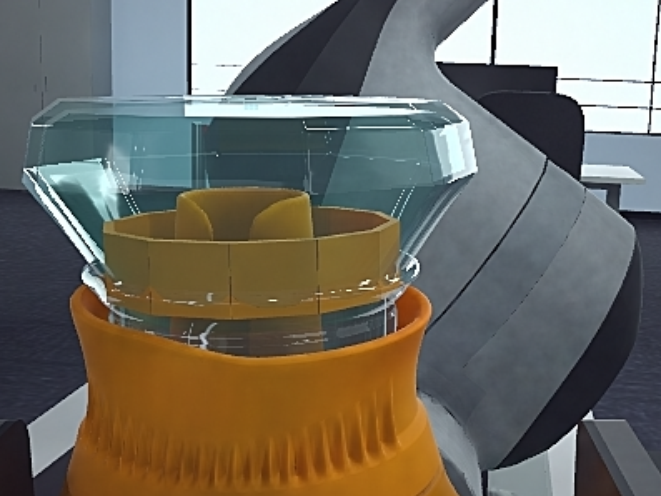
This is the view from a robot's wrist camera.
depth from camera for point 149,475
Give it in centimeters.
12.7

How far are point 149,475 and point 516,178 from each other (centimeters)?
24.9

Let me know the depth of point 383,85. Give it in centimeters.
34.9

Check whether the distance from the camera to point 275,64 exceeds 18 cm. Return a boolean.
True

